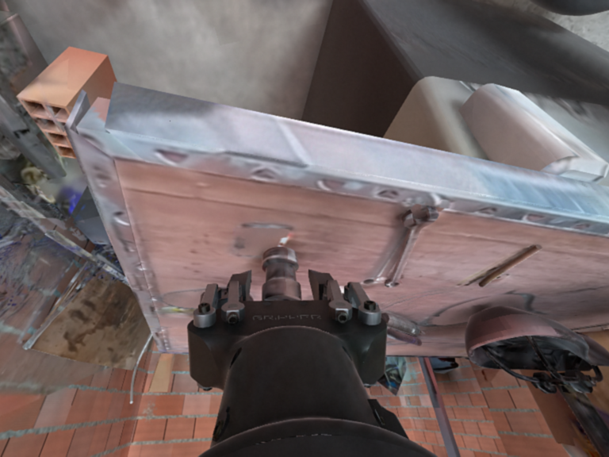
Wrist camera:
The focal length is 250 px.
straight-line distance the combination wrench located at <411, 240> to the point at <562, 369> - 41.1 centimetres.
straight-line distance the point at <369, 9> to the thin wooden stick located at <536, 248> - 54.8 centimetres.
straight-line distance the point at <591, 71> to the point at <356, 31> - 46.0 centimetres.
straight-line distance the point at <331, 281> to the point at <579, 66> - 75.3 centimetres.
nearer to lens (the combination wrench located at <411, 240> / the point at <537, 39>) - The combination wrench located at <411, 240>.
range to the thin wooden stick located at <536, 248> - 25.1 centimetres.
